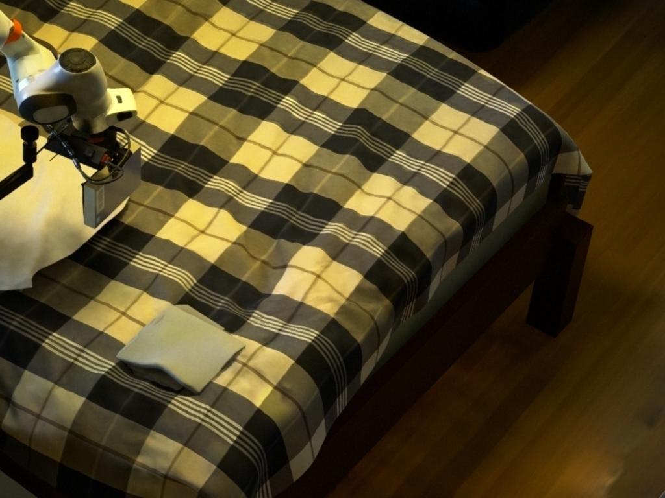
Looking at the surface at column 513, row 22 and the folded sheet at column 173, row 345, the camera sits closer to the folded sheet at column 173, row 345.
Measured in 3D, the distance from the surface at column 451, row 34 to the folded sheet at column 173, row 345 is 6.1 ft.
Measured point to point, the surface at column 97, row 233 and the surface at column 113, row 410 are 1.7 ft apart.
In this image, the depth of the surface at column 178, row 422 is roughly 14.1 ft.
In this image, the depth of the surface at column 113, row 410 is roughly 14.2 ft.
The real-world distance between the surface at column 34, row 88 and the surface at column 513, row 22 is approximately 6.7 ft.
